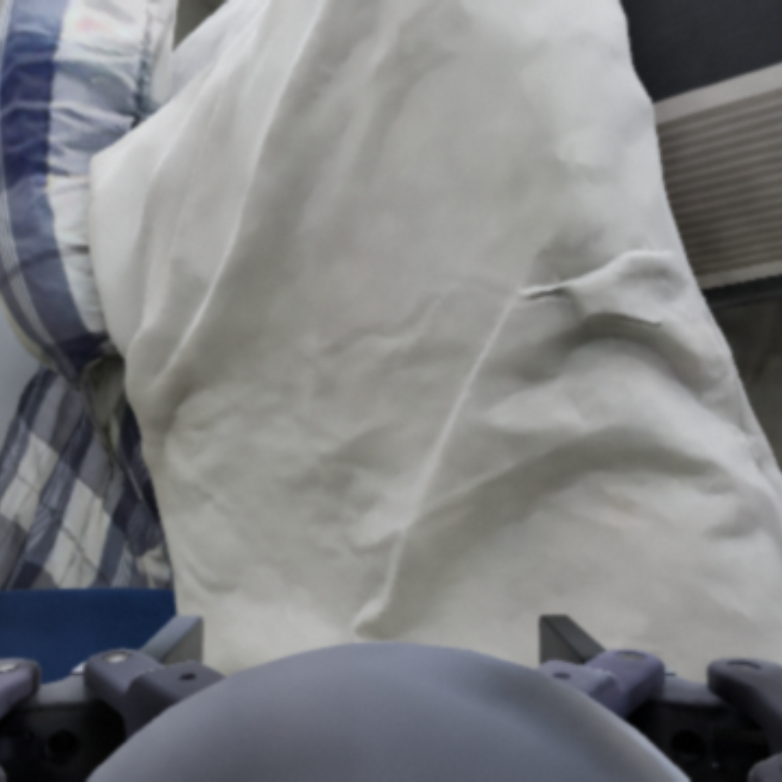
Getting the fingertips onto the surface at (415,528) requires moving 25 millimetres right, 11 millimetres up and 151 millimetres forward.
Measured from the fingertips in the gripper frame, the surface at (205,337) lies 105 millimetres left, 121 millimetres up and 275 millimetres forward.
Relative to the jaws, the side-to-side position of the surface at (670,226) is 129 millimetres right.
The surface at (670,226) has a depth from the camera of 301 millimetres.
